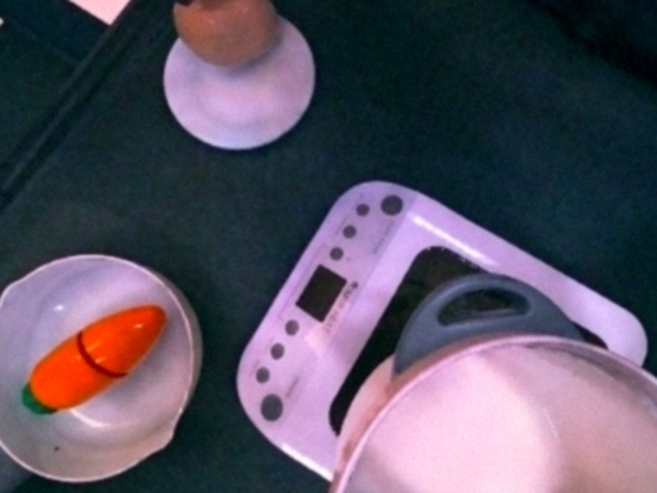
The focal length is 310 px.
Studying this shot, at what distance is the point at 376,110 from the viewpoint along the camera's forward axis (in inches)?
8.26

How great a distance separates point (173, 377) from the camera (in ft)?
0.635

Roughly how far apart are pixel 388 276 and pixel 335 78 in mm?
145

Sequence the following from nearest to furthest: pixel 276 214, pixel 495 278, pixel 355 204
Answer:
pixel 495 278 < pixel 355 204 < pixel 276 214

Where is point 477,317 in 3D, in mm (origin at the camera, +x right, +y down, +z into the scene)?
(46, 22, 92)

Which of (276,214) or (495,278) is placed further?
(276,214)

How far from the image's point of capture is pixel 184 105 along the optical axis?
0.207m

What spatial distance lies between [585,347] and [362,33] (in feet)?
0.750

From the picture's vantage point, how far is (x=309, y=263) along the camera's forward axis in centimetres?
17.6

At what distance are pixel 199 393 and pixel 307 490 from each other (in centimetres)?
8.8

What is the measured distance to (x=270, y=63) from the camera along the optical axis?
0.702 ft

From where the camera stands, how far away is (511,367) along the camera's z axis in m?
0.131

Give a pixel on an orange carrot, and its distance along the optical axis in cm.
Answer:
[58,390], 16.2 cm

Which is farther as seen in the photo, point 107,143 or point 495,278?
point 107,143

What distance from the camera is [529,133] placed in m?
0.203

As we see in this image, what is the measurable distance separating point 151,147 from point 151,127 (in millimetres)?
14

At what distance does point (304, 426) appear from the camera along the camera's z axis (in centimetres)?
15.7

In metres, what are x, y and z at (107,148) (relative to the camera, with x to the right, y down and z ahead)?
(-0.149, -0.067, 0.216)

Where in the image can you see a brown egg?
(243, 13)
